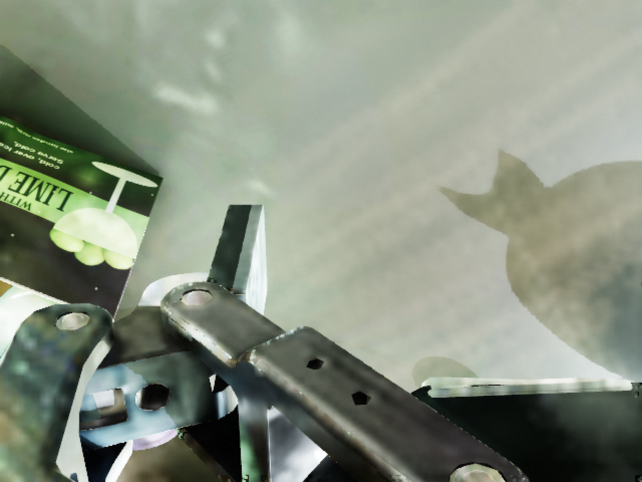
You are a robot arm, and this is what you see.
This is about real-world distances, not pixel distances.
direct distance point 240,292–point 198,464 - 424 millimeters.
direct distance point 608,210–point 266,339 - 334 millimeters.
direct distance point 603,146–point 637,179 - 30 millimeters.
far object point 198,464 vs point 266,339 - Point 198,464.
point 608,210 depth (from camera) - 396 millimeters.
